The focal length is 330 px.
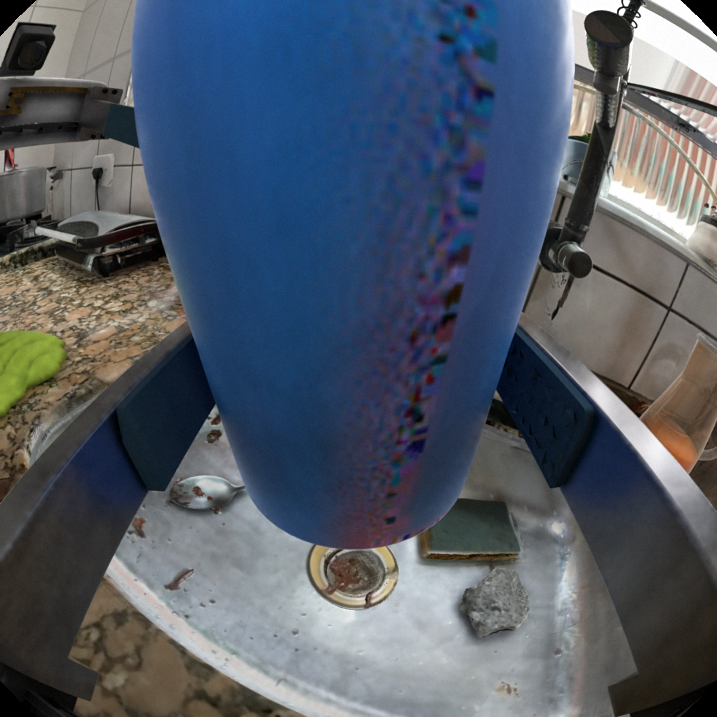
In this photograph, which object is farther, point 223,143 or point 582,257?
point 582,257

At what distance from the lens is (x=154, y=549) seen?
0.238 meters

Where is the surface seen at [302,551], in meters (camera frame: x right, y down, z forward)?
(-0.056, 0.194, 0.292)

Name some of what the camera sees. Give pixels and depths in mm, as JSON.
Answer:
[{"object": "silver sandwich press", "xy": [91, 245], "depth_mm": 352}, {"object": "black sink faucet", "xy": [592, 186], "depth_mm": 223}, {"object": "blue cup", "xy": [306, 163], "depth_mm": 27}]

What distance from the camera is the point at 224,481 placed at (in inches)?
12.94

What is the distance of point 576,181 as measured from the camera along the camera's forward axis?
0.966 ft

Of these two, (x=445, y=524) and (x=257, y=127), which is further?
(x=445, y=524)

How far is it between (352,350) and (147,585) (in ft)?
1.052

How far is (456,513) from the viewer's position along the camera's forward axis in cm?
34.0

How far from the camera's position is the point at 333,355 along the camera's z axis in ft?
0.132

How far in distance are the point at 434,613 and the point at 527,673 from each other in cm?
12.3

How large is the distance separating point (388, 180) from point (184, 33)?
3.0 cm

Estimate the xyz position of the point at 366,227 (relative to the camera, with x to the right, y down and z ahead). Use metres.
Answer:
(0.001, -0.013, 0.031)

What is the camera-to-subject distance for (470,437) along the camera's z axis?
0.061 m

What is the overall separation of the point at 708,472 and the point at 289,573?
0.532 metres

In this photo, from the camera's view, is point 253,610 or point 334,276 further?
point 253,610

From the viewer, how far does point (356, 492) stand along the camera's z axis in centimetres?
5.5

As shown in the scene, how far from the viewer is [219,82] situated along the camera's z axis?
23 millimetres
